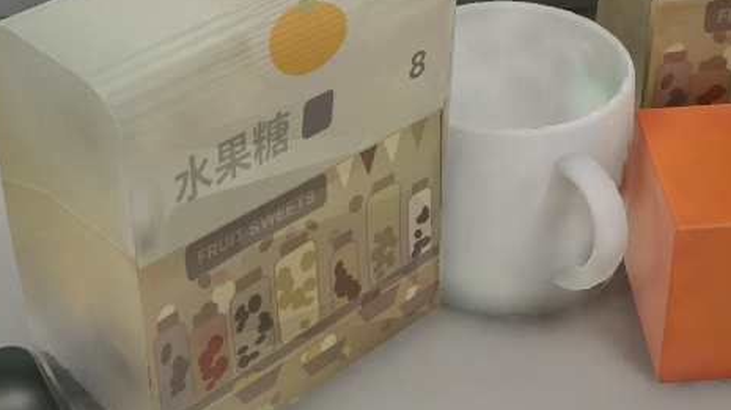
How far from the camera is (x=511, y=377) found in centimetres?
46.7

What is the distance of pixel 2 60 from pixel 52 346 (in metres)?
0.08

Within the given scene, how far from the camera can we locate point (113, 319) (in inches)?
16.37

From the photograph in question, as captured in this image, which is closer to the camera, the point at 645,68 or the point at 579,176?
the point at 579,176

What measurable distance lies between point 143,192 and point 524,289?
128mm

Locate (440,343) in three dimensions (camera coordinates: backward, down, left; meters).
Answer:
(-0.479, 0.036, -0.019)

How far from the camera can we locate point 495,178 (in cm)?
45.6

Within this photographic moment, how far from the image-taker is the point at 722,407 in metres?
0.46

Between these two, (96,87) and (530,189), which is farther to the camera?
(530,189)

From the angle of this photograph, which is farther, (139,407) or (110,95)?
(139,407)

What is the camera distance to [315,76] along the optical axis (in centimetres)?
40.7

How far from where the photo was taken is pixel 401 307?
0.48m

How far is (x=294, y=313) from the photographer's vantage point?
44.4cm

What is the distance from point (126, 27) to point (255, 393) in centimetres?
10.3

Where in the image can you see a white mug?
(562, 184)

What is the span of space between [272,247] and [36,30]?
0.08 meters

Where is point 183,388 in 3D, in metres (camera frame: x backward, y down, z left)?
(-0.427, 0.042, 0.042)

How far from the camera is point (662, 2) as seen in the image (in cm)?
47.1
